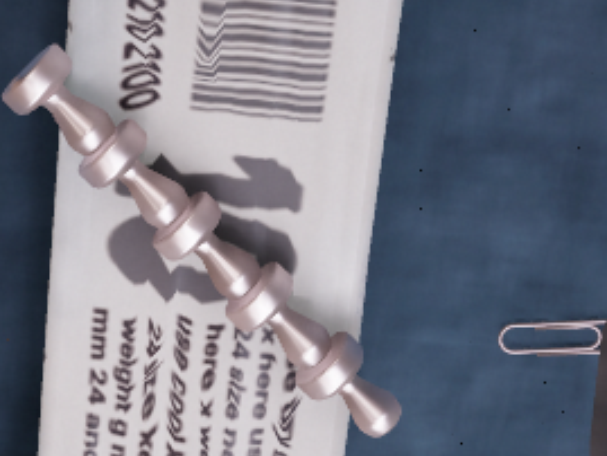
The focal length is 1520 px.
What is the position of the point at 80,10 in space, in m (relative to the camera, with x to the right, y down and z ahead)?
(-0.033, -0.032, 0.222)

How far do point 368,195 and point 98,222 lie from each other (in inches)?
1.64

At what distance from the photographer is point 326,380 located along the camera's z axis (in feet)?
0.765

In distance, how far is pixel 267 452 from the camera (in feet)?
0.811

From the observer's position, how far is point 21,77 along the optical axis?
217 mm

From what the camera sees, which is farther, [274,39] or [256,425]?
[256,425]

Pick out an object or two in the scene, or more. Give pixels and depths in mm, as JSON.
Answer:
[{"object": "beaded rod", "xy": [335, 355], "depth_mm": 234}]

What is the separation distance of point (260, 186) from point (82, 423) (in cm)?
4.9

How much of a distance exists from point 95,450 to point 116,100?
0.191 feet

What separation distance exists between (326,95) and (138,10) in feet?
0.101

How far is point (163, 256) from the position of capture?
0.230 meters

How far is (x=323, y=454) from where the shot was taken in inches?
9.74

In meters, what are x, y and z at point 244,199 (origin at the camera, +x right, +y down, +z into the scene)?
(-0.009, -0.004, 0.233)

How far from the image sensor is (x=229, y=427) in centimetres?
24.5

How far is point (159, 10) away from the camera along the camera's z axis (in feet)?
0.730

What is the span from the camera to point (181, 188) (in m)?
0.228
